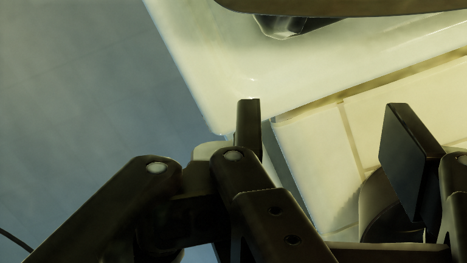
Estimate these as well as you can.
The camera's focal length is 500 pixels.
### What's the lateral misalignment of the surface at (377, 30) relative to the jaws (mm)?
right: 48 mm

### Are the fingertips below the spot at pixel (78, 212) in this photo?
nope

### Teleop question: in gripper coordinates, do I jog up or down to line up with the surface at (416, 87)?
down

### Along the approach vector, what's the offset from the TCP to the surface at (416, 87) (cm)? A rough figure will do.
12 cm

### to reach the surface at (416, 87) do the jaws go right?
yep

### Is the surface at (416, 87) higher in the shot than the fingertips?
yep

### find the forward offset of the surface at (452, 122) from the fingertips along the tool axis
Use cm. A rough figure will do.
13 cm

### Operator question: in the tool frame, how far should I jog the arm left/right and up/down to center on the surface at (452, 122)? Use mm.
right: 103 mm and down: 59 mm

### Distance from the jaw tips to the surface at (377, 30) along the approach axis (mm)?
117 mm

